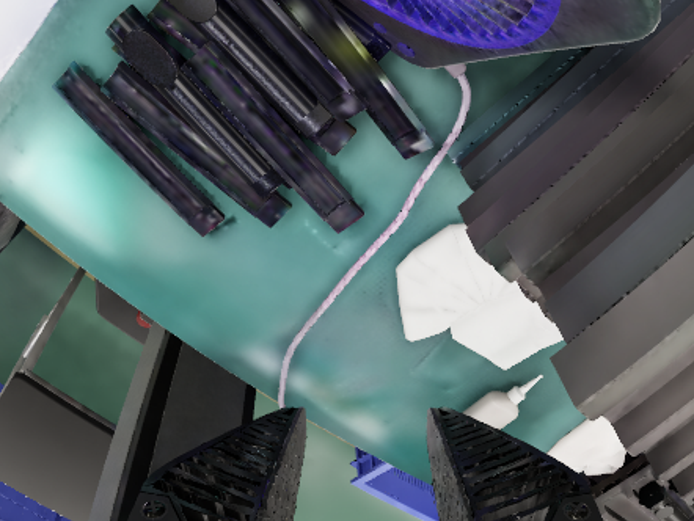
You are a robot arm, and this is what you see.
**Question:** Is the black tube near x=162, y=63 less than 10 centimetres away from the gripper tips or not?
**Answer:** No

**Question:** Going 14 centimetres along the direction the fingers point: short of the gray tray near x=595, y=131 still?
**Answer:** No

**Question:** Does the gray tray near x=595, y=131 lie on the left-hand or right-hand side of the gripper?
**Answer:** right

**Question:** Give the vertical distance between the gripper's pointing direction and the gray tray near x=595, y=131 in the hand-mounted camera view. Report lengths in centimeters. Digits only. Count down as positive.
**Answer:** -7.3

